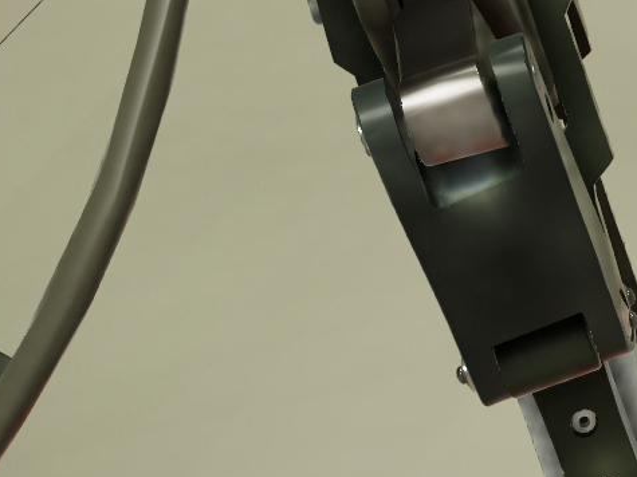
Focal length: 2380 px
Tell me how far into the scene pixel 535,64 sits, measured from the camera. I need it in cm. 31.9 cm
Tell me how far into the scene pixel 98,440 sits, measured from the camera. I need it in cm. 165.9 cm
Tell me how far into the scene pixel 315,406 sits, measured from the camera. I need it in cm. 166.0 cm
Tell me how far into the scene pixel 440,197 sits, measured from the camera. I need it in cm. 32.8 cm
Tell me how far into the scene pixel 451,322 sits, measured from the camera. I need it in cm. 33.9 cm
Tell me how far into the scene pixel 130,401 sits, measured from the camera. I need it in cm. 167.5 cm
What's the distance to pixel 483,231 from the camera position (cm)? 32.9 cm
